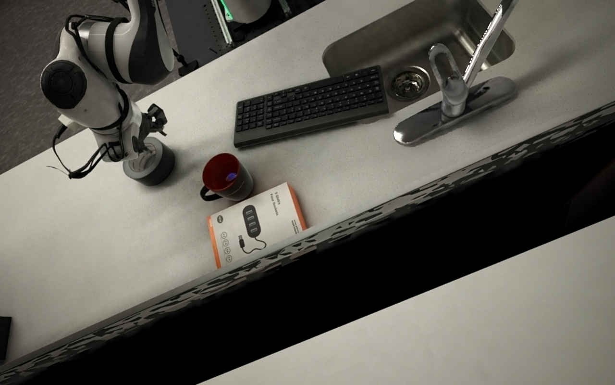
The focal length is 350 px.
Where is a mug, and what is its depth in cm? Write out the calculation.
Position in the image: (219, 162)
Edge pixels: (202, 177), (251, 177)
Span in the image = 251 − 202 = 49 px
Actual span ≈ 10.4 cm
Distance = focal length × actual span ÷ span in the image = 350 × 10.4 ÷ 49 = 74.3 cm
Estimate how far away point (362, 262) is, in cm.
154.3
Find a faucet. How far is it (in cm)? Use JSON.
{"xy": [508, 10], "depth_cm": 62.4}
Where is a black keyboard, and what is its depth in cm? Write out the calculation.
Position in the image: (253, 127)
Edge pixels: (234, 123), (384, 88)
Span in the image = √((384 − 234)² + (123 − 88)²) = 154 px
Actual span ≈ 36.4 cm
Distance = focal length × actual span ÷ span in the image = 350 × 36.4 ÷ 154 = 82.7 cm
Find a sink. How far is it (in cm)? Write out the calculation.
Position in the image: (413, 83)
Edge pixels: (392, 85), (422, 85)
Span in the image = 422 − 392 = 30 px
Actual span ≈ 8.0 cm
Distance = focal length × actual span ÷ span in the image = 350 × 8.0 ÷ 30 = 93.3 cm
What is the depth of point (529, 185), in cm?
145.6
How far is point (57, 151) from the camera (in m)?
1.061
